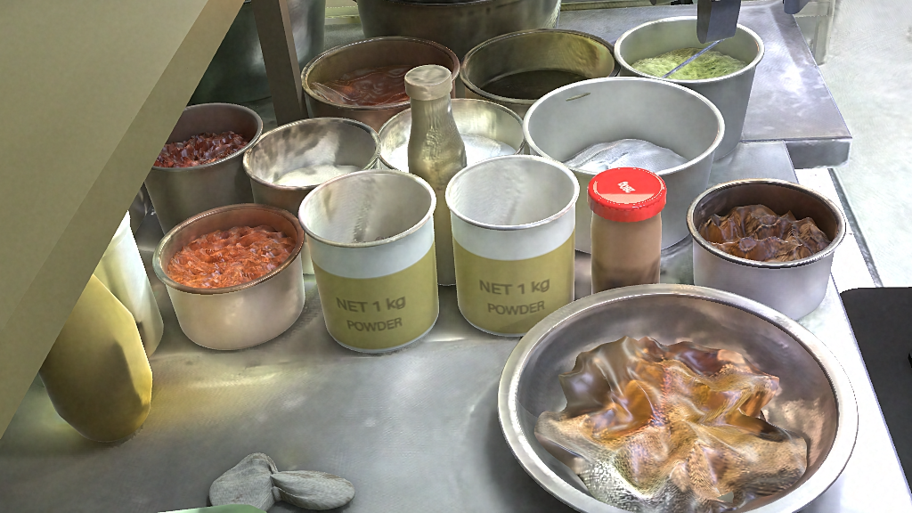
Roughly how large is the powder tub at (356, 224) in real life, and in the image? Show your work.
Physical size ~ 16.6 cm
Opposite edges: (366, 169), (371, 352)
Size in the image = sqrt((371 - 366)**2 + (352 - 169)**2) = 183 px
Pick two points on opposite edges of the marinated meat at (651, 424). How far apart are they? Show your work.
Physical size ~ 18.4 cm
Opposite edges: (536, 424), (773, 424)
Size in the image = 773 - 536 = 237 px
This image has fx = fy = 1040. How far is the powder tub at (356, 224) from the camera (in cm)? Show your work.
Distance = focal length * physical size / size in the image = 1040 * 16.6 / 183 = 94.3 cm
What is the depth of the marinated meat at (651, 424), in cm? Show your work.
Distance = focal length * physical size / size in the image = 1040 * 18.4 / 237 = 80.7 cm
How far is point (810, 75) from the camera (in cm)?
128.2
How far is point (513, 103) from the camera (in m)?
1.093
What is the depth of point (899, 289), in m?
1.761
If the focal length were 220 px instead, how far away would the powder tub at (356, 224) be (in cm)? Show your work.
Distance = focal length * physical size / size in the image = 220 * 16.6 / 183 = 20.0 cm
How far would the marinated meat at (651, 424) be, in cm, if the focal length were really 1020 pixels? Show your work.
Distance = focal length * physical size / size in the image = 1020 * 18.4 / 237 = 79.2 cm
